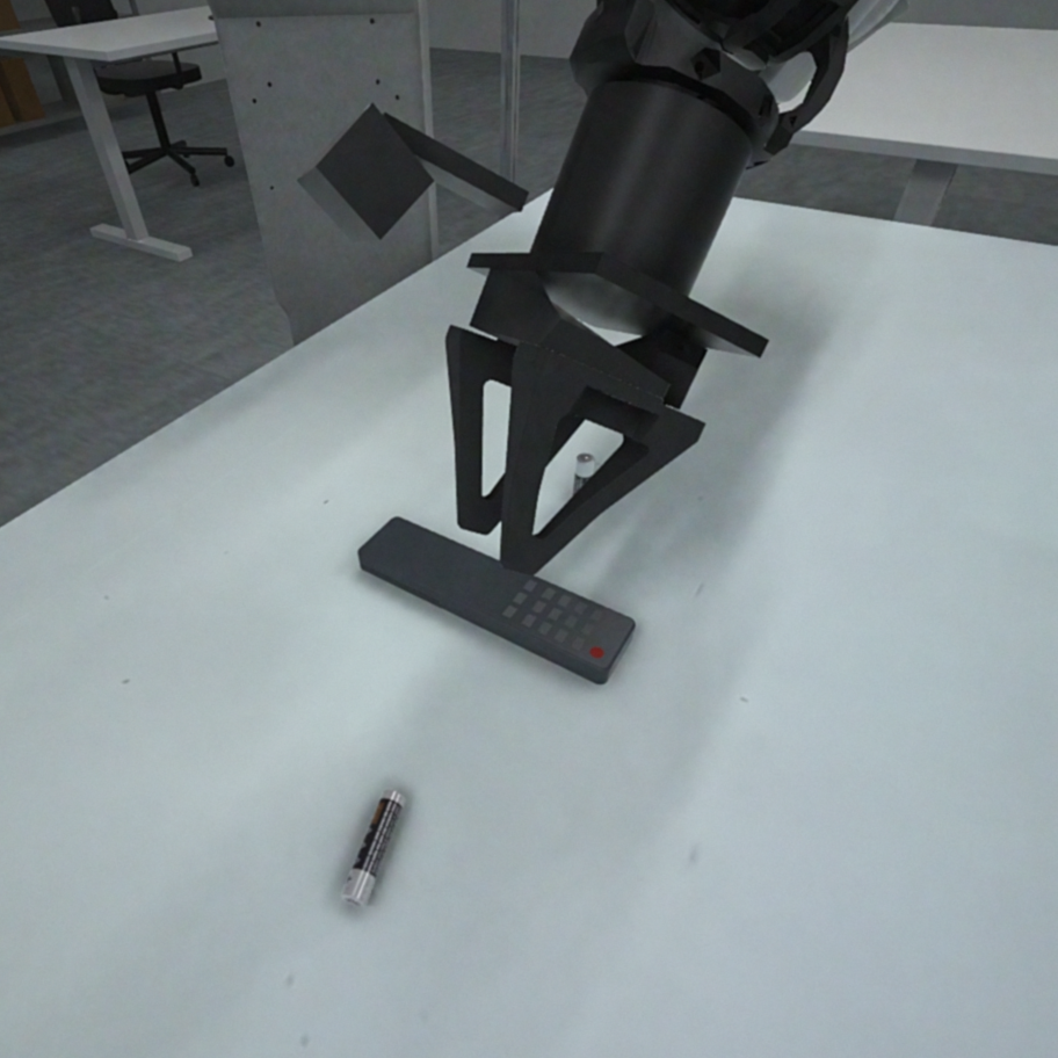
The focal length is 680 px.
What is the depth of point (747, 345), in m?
0.205
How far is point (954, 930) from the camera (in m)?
0.246
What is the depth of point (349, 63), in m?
0.622
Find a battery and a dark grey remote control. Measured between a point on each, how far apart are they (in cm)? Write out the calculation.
Battery: pixel (385, 805), depth ≈ 27.4 cm
Dark grey remote control: pixel (571, 645), depth ≈ 32.5 cm
Offset in the image plane ≈ 10.1 cm
Depth offset = 32.5 − 27.4 = 5.1 cm
Total distance = √(offset in the image plane² + depth offset²) = √(10.1² + 5.1²) = 11.3 cm
